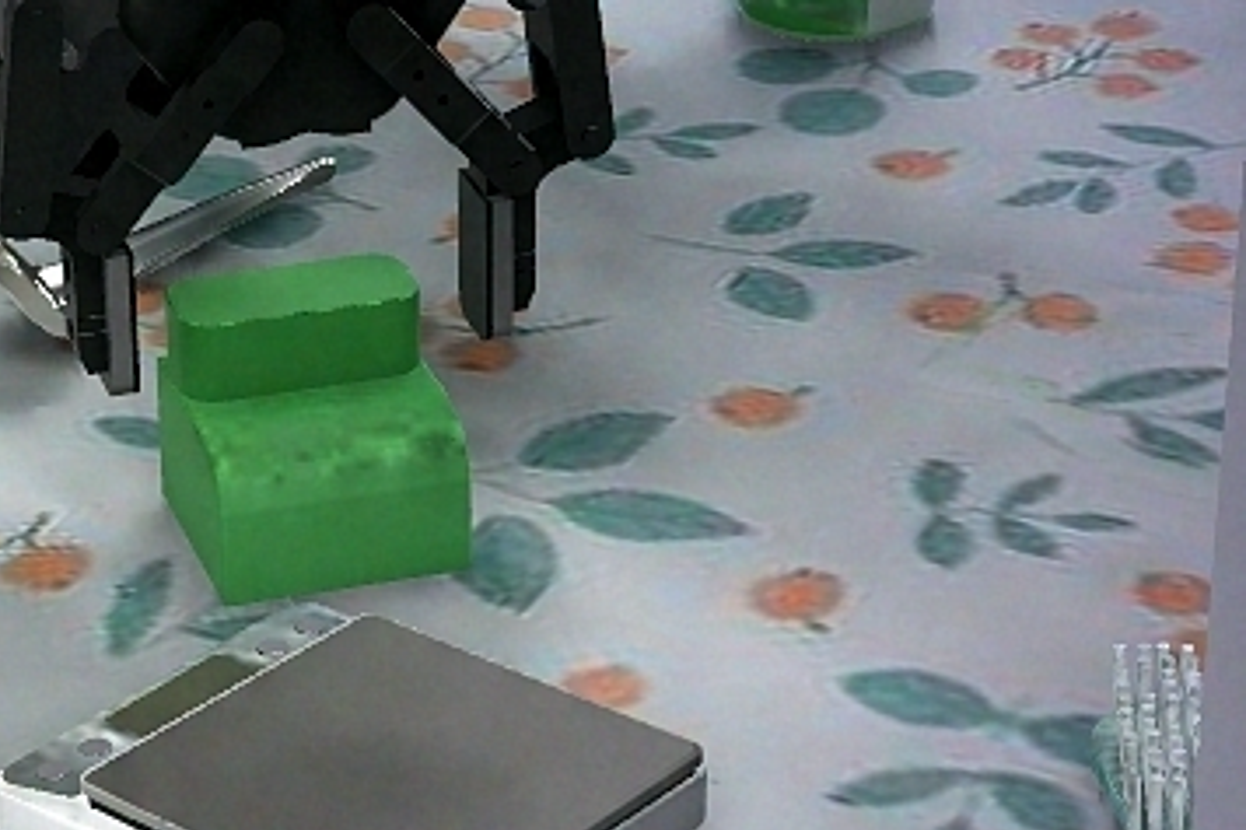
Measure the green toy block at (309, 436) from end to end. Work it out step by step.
True size ~ 8.2 cm
Endpoints: (283, 266), (333, 591)
Size in pixels = sqrt((333 - 283)**2 + (591 - 266)**2) = 329 px
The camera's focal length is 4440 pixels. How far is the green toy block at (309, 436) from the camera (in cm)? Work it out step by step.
Distance from the camera = focal length * true size / size in pixels = 4440 * 8.2 / 329 = 110.7 cm
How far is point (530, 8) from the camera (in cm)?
103.0
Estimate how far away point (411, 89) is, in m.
1.019
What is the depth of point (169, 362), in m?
1.075
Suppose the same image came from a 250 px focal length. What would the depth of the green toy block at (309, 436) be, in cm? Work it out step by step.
Distance from the camera = focal length * true size / size in pixels = 250 * 8.2 / 329 = 6.2 cm
